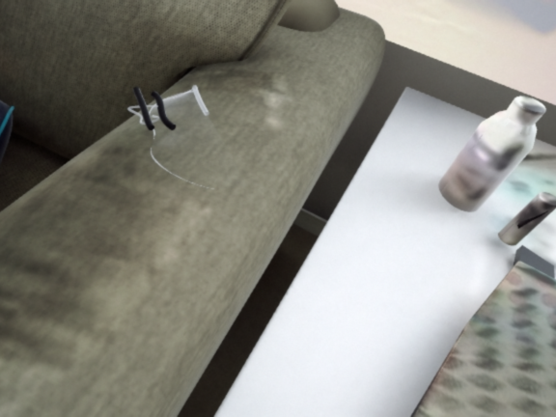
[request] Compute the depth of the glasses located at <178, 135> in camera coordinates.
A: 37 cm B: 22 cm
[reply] A
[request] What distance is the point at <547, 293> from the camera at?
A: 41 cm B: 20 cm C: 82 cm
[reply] A
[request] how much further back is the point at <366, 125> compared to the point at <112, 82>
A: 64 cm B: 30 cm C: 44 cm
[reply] C
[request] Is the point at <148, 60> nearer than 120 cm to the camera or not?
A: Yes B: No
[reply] A
